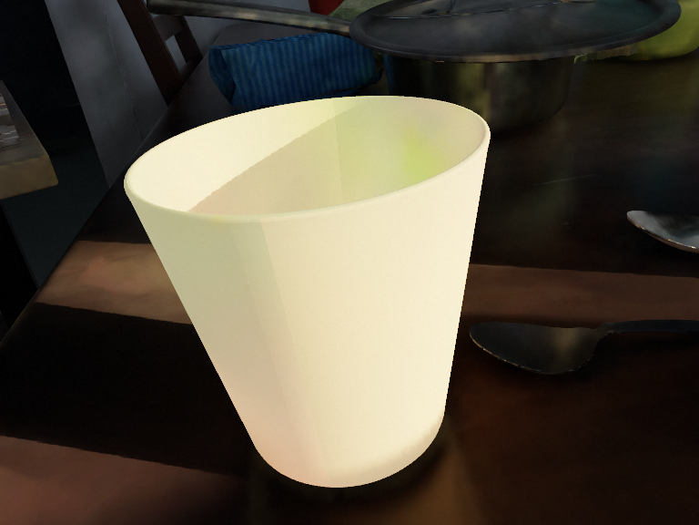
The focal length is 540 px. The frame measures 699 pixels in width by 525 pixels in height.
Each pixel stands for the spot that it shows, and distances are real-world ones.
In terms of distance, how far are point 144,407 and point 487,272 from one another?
14.1 centimetres

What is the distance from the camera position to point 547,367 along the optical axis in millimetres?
172

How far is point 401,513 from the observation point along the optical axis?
0.443 feet

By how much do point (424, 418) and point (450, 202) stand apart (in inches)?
2.44

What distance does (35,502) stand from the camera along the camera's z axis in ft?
0.49

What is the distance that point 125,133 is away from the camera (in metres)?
1.39

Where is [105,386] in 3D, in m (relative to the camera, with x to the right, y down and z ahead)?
(-0.085, 0.043, 0.190)

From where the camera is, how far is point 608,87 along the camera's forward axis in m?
0.45

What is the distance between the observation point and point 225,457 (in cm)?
15.7

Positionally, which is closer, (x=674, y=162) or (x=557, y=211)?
(x=557, y=211)

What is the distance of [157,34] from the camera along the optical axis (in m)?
0.74

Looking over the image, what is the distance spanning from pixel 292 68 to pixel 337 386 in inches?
17.65

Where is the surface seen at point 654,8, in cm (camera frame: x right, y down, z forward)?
(18.0, -14.9, 32.0)

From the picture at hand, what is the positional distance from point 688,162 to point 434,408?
249 mm

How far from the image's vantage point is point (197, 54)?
110.8 centimetres

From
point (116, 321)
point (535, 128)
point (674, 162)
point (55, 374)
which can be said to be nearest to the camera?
point (55, 374)

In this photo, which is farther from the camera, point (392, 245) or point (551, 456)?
point (551, 456)
